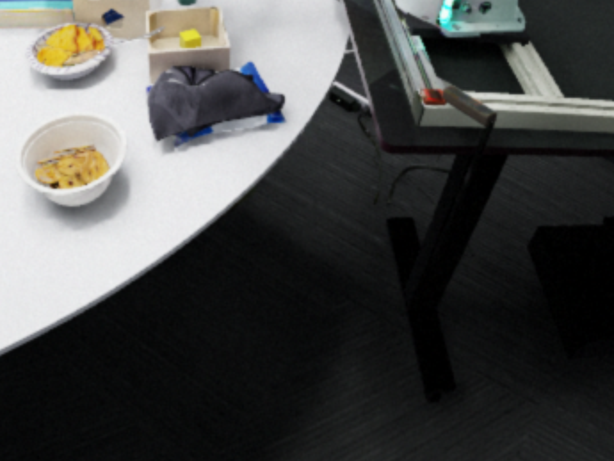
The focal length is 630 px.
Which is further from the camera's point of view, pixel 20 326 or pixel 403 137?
pixel 403 137

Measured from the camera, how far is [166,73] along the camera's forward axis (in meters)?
0.90

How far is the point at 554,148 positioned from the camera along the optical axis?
0.83 m

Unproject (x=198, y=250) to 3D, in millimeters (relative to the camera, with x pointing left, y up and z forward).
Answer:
(305, -55, 1740)

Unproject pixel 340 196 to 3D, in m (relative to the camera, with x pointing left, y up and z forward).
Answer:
(-0.104, 0.104, 1.924)

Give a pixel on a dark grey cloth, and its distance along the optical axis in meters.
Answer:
(228,89), 0.888 meters

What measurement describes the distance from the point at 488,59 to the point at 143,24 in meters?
0.59

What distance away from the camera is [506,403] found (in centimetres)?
151.7

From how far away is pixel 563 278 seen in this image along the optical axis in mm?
1545

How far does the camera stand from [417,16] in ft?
3.03

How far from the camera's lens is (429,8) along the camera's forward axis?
35.60 inches

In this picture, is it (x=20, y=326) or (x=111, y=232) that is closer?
(x=20, y=326)

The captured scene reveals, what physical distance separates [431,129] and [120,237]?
1.430ft

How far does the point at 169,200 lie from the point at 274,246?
0.96 m

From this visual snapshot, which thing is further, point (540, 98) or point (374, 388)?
point (374, 388)

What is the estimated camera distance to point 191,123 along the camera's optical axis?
2.848 feet

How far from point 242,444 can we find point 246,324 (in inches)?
12.88

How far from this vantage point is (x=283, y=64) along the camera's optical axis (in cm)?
104.0
